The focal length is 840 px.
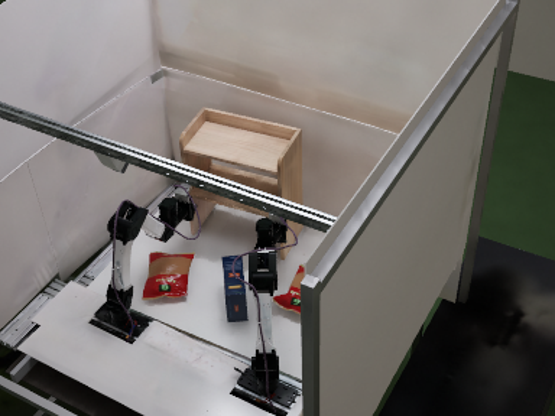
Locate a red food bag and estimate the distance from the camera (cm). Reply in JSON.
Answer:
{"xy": [162, 278], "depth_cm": 309.0}

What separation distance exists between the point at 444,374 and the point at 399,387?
0.179 metres

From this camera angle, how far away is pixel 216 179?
76.47 inches

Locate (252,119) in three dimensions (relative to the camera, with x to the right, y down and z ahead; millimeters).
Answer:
(-93, -327, 3087)

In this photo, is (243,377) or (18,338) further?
(18,338)

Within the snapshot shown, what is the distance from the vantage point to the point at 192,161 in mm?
3157

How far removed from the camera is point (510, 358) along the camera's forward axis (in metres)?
3.179

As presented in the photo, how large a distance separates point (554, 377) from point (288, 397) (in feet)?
3.446

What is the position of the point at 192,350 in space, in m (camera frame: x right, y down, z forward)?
(-0.293, 0.493, 2.901)

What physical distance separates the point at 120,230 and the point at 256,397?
2.348ft

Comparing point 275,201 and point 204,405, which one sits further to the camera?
point 204,405

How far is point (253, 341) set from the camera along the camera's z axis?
2928 mm

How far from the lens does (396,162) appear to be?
196.6cm

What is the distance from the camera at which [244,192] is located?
1.897 metres

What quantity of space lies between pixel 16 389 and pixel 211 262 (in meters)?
0.856

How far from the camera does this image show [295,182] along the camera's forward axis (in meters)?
3.121

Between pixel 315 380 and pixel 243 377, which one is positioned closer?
pixel 315 380

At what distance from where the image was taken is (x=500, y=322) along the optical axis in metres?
3.311
